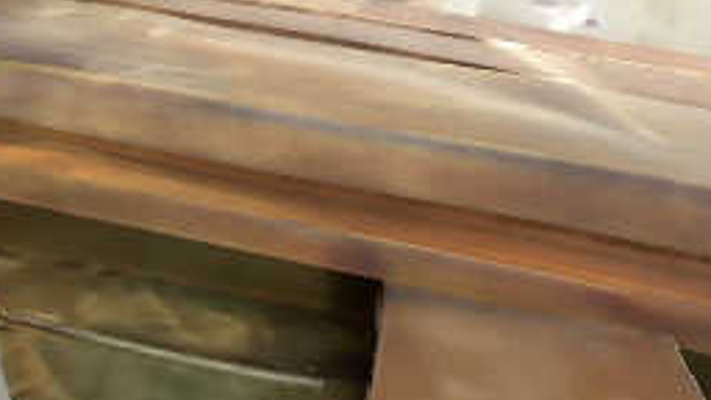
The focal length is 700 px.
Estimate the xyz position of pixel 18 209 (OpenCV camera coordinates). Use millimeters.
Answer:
(-137, 4, 260)

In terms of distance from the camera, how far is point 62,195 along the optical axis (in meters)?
0.214

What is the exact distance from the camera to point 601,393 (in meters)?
0.204

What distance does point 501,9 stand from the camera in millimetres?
564

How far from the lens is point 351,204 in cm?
24.2

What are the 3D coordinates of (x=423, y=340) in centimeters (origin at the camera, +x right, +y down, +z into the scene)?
(1.5, 3.8, 20.9)

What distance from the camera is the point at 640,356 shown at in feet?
0.729

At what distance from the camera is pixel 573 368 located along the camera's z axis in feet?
0.692

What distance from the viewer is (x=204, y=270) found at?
24.8 centimetres

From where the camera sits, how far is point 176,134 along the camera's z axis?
227mm

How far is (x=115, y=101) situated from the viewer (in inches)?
8.74
